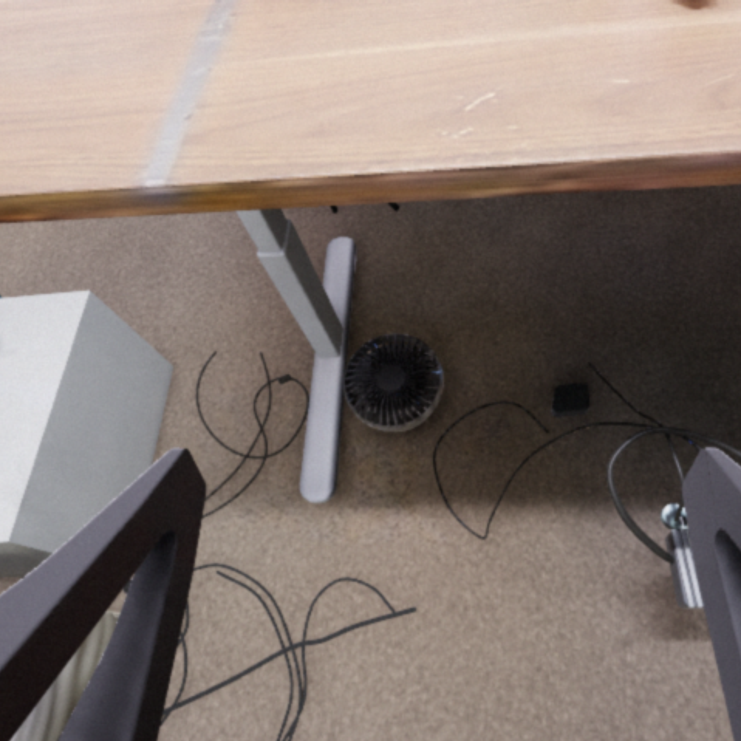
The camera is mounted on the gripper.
Q1. Distance the end effector must still advance to draw even with pixel x=381, y=105?
A1. 29.0 cm.

Q2. How should I move, left or right, to get my gripper in line with pixel x=368, y=37?
A2. Left.

Q3. Pixel x=381, y=105, left of the hand or right of it?
A3. Left.

Q4. How far to go forward till I'm level with pixel x=441, y=14?
A4. 37.2 cm.

Q5. What is the forward (approach-axis) distance from the jaw tips to pixel x=368, y=37?
A5. 35.8 cm.

